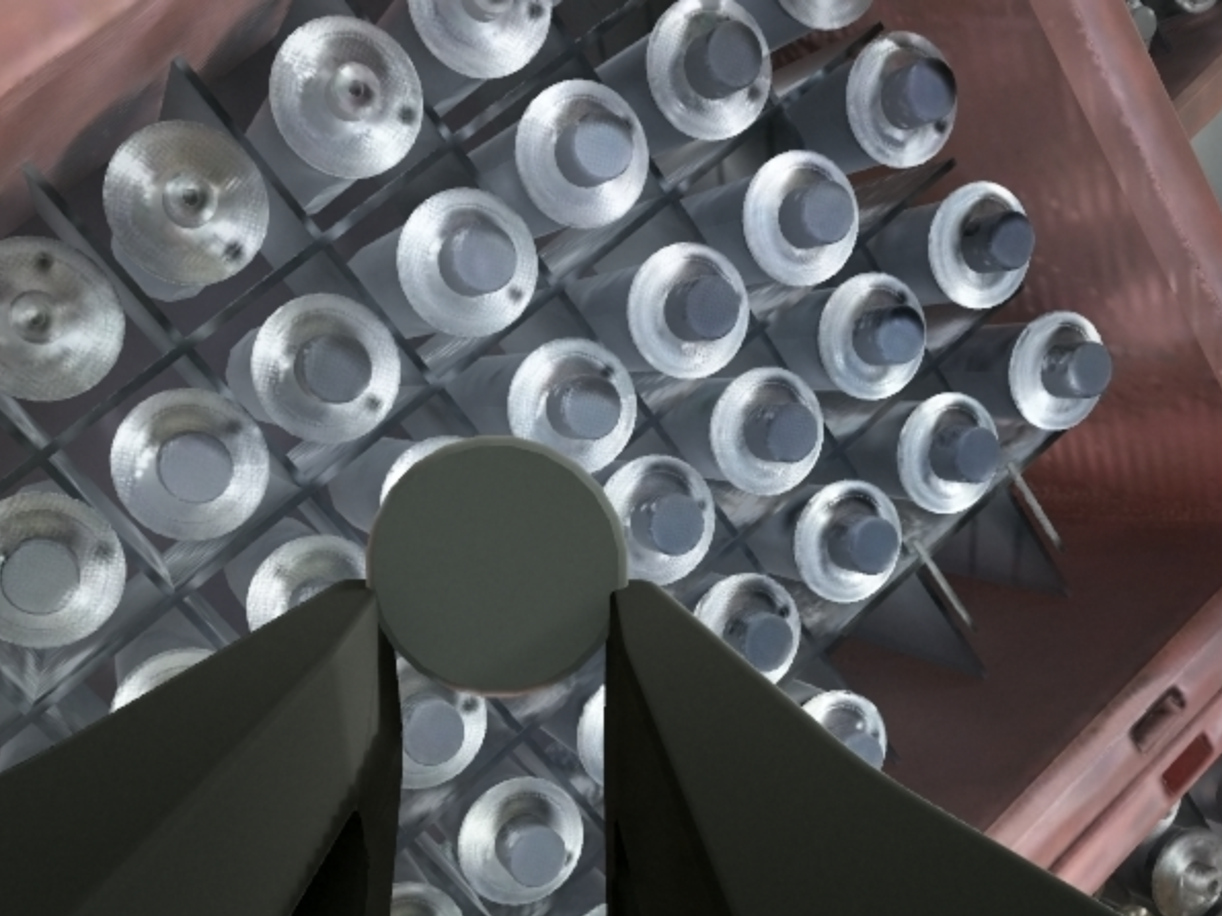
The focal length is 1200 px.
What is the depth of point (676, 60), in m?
0.281
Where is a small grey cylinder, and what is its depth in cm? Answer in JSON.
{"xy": [483, 613], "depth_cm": 6.8}
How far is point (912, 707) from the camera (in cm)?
37.7
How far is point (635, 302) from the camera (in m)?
0.288
